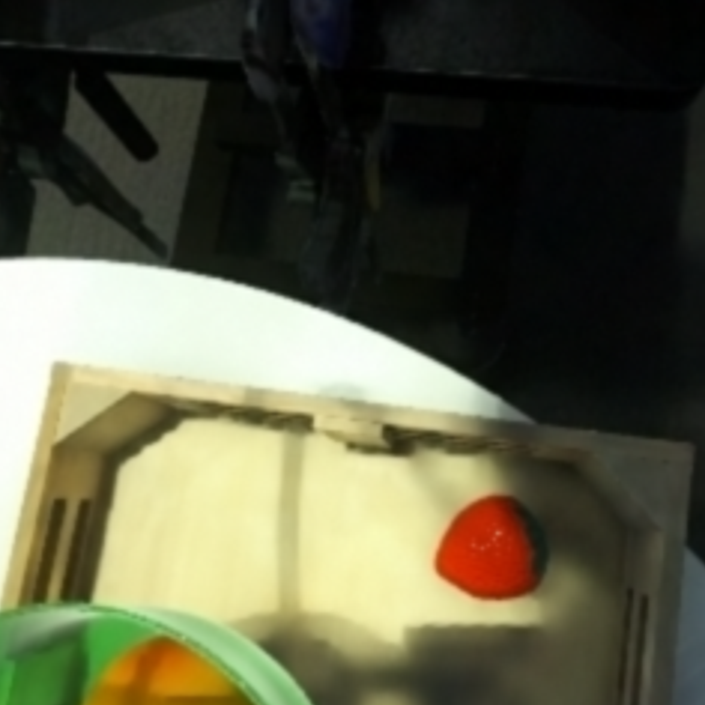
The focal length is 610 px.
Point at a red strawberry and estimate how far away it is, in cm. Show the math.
Location: (476, 551)
Opposite edges: (451, 520), (540, 579)
Size in pixels = √((540 - 451)² + (579 - 520)²) = 107 px
Real size ≈ 4.4 cm
Distance = focal length · real size / size in pixels = 610 · 4.4 / 107 = 25.1 cm
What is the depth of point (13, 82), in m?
0.378
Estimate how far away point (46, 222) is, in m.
1.208
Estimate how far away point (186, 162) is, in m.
1.188
